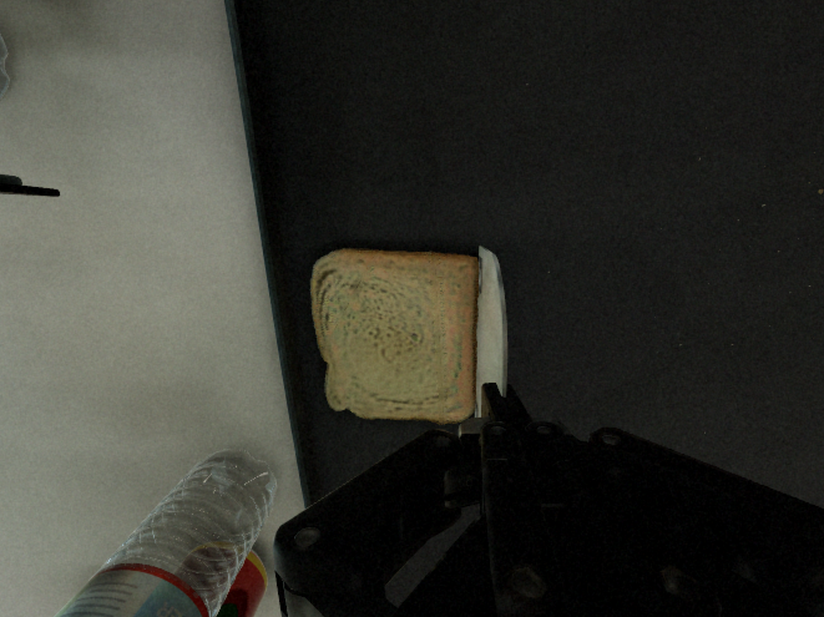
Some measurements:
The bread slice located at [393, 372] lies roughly 8.7 cm from the fingertips.
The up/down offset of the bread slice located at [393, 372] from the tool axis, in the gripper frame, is 1.3 cm down.
